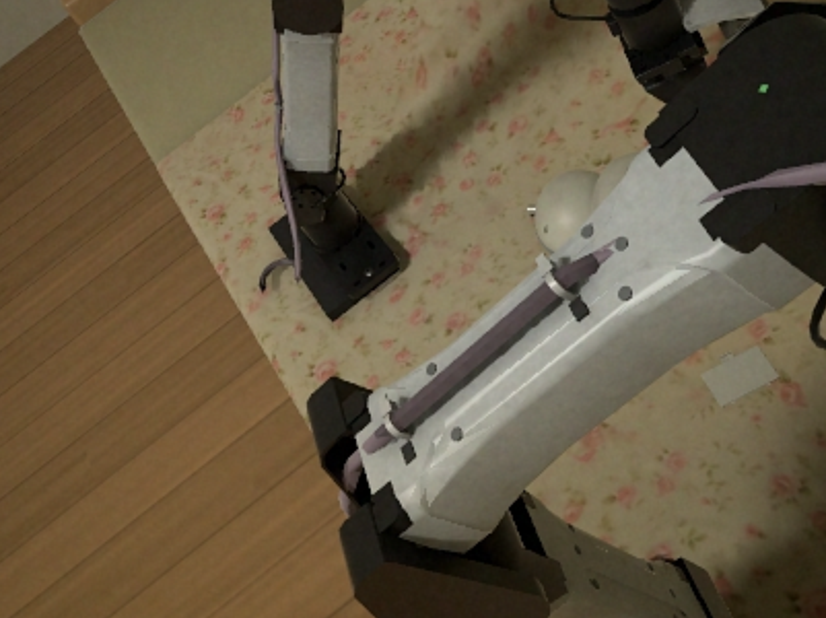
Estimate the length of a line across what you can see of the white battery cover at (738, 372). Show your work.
Real span ≈ 5.6 cm
Endpoints: (708, 389), (766, 358)
Span in pixels = √((766 − 708)² + (389 − 358)²) = 66 px
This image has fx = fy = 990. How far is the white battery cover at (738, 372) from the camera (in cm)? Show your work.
Depth = focal length × real span ÷ span in pixels = 990 × 5.6 ÷ 66 = 84.0 cm
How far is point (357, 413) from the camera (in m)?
0.414
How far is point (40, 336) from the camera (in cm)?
211.7
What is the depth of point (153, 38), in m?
1.638
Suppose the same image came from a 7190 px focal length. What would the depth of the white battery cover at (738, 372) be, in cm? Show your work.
Depth = focal length × real span ÷ span in pixels = 7190 × 5.6 ÷ 66 = 610.1 cm
